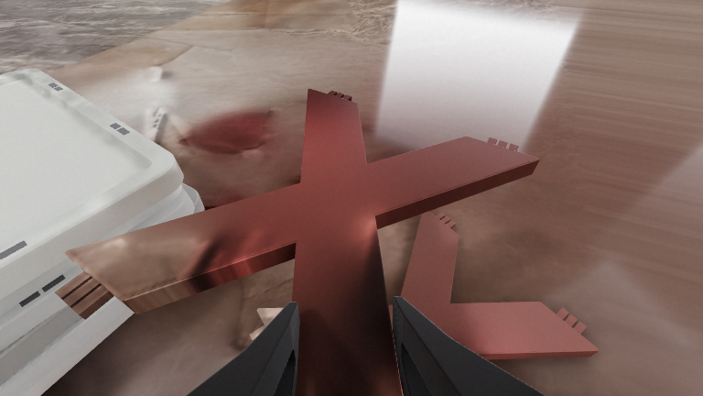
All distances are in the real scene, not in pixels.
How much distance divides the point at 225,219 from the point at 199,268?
2.5 centimetres

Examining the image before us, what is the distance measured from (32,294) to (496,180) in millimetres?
266

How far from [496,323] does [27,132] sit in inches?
14.62

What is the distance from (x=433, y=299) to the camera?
0.228 meters

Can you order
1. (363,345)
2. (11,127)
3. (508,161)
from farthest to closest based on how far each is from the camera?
1. (11,127)
2. (508,161)
3. (363,345)

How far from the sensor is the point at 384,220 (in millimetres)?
149

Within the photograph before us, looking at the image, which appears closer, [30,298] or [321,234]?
[321,234]

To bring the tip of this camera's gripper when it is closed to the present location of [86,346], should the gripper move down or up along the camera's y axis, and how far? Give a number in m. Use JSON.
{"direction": "down", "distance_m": 0.059}

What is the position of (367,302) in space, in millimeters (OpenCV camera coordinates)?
(6, 38, 114)

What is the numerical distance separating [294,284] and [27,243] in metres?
0.149

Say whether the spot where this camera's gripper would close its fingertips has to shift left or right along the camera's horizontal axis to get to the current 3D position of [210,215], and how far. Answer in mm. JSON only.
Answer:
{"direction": "left", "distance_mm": 62}

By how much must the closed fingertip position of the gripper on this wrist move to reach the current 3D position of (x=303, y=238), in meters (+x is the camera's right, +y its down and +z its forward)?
(-0.018, -0.023, 0.024)

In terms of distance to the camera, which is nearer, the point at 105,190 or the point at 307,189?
the point at 307,189

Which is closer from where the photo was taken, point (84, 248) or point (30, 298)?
point (84, 248)

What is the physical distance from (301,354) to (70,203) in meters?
0.177

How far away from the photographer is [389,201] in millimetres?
149

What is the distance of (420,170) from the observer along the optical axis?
165 millimetres

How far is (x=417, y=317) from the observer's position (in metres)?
0.087

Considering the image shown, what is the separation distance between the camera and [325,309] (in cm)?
11.2

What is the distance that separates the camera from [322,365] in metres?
0.099

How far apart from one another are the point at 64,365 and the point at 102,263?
140 millimetres

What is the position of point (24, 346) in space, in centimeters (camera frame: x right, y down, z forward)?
(-18.4, 8.3, 17.7)

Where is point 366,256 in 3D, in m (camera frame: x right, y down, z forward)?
(0.006, 0.023, 0.128)

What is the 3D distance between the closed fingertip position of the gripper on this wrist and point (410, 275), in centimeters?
14.2

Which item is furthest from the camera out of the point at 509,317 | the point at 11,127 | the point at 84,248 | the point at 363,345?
the point at 11,127

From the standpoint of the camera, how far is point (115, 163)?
0.212 meters

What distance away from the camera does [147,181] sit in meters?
0.193
